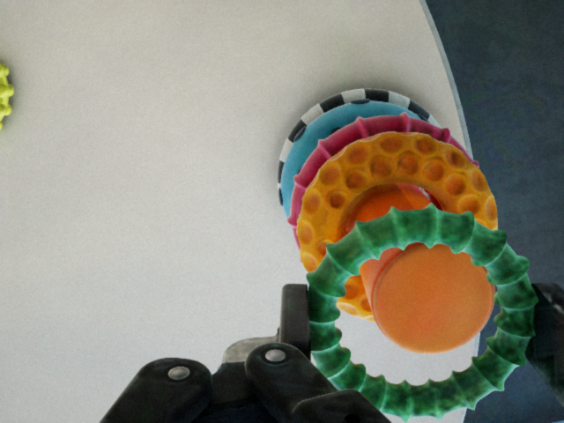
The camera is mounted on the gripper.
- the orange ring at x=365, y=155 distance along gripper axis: 3.7 inches.
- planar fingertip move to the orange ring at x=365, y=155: 0.1 inches left; 1.0 inches up.
